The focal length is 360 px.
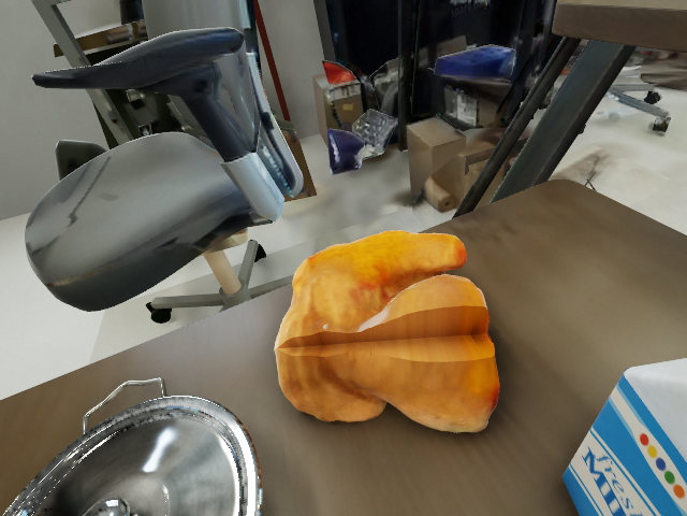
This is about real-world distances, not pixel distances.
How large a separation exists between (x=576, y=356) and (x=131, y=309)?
1521mm

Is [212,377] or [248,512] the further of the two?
[212,377]

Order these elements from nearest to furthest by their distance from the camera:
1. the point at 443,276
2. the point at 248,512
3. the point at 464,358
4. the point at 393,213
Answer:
the point at 248,512 → the point at 464,358 → the point at 443,276 → the point at 393,213

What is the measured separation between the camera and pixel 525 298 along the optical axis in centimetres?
20.6

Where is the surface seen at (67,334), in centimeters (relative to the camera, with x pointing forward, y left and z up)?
(135.1, 99.1, -27.5)

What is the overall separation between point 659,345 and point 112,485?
244 millimetres

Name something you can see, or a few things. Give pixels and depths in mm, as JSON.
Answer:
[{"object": "steel pot", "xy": [98, 407], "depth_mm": 174}]

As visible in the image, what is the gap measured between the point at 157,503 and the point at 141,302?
1460mm

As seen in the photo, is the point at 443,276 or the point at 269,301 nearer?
the point at 443,276

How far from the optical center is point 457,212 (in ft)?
0.910

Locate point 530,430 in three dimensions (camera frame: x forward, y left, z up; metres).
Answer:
(0.153, -0.082, -0.075)

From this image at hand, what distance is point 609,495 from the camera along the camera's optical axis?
0.345 feet

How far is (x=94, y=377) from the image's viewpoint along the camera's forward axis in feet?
0.728

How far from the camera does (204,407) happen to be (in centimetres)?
15.1

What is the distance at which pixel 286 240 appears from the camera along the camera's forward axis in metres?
1.527

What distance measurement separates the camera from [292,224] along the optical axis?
160.9 centimetres

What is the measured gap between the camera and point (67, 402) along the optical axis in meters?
0.212

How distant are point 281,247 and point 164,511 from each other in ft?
4.552
